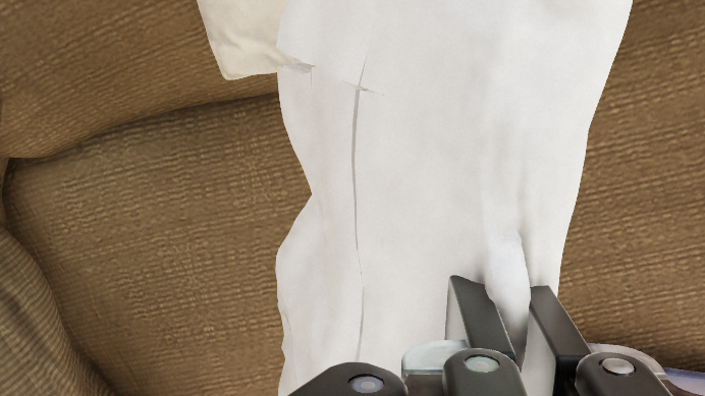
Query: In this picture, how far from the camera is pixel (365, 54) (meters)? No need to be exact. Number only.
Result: 0.18
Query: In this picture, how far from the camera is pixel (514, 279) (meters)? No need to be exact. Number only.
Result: 0.15
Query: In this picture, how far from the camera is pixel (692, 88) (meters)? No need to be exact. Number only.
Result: 0.42
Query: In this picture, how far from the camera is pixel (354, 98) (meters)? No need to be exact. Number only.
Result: 0.18
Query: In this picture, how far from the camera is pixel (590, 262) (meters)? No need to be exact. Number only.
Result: 0.45
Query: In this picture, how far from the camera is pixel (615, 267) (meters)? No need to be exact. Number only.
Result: 0.45
